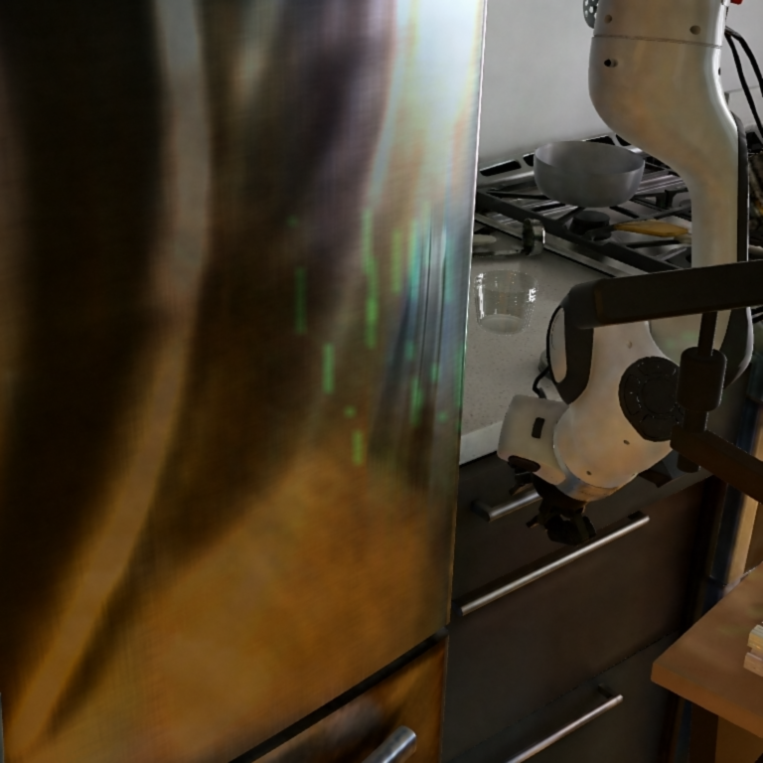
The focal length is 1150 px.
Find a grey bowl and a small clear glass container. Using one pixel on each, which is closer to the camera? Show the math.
Grey bowl: pixel (601, 165), depth ≈ 193.5 cm
Small clear glass container: pixel (504, 313), depth ≈ 146.2 cm
Depths: 146.2 < 193.5
Closer to the camera: small clear glass container
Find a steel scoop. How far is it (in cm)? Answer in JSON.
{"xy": [530, 241], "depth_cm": 177.2}
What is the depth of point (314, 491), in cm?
81.4
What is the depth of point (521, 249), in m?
1.755
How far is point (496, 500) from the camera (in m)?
1.299
